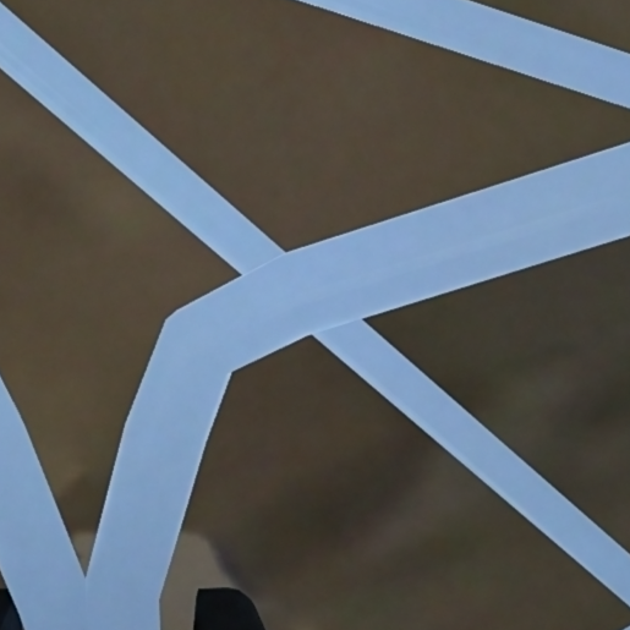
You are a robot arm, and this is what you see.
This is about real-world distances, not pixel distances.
the point at <223, 615> / the point at <340, 279> distance: 2.5cm
nearest to cam (the point at <409, 15>|the point at <340, 279>): the point at <340, 279>
more distant: the point at <110, 597> or the point at <21, 71>: the point at <21, 71>
real distance the point at <21, 71> to the point at <289, 339>: 5.6cm
the point at <289, 339> distance from viewpoint: 7.1cm
